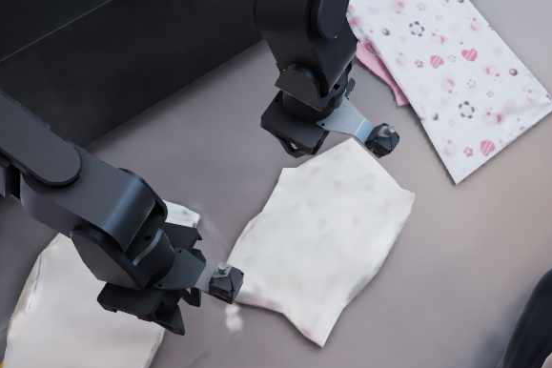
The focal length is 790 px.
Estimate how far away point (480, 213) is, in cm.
98.3
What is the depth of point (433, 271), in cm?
95.0
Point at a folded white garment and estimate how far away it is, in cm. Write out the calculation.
Pixel: (307, 235)
Edges: (266, 203), (376, 273)
Size in pixels = √((376 - 266)² + (273 - 203)²) = 130 px
Physical size ≈ 16.0 cm
Depth = focal length × physical size / size in pixels = 790 × 16.0 / 130 = 97.2 cm
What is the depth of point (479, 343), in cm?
90.9
